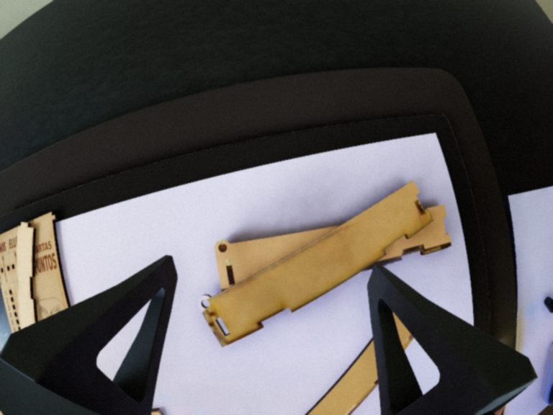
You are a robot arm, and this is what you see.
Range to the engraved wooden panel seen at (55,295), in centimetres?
12.4cm
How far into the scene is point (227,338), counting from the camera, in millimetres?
120mm
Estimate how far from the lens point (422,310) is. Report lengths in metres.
0.067m
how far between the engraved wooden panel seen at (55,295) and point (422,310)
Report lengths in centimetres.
20.0cm
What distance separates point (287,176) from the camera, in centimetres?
14.2cm
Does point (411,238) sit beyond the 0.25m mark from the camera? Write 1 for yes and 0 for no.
0
